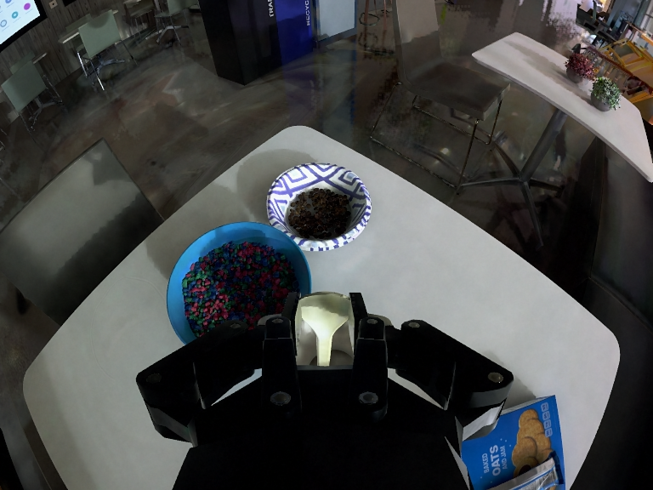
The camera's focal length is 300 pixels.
Distance from the jaw tips to the patterned paper bowl seen at (296, 183) along the approach axis, in cm? 29.8
The patterned paper bowl seen at (296, 183) — left of the gripper or not? Reply YES or NO. YES.
